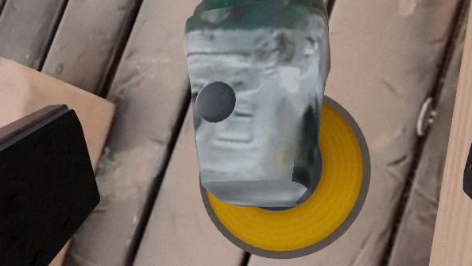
wrist-cam fingertip alignment to the surface at (x=299, y=254): right by 1 inch; down by 4 inches
required TCP move to reach the surface at (x=240, y=189): left by 1 inch; down by 2 inches; forward by 2 inches
remaining TCP advance to the green angle grinder @ (x=255, y=148): 2 inches
gripper approach offset of the surface at (x=277, y=80): 3 inches
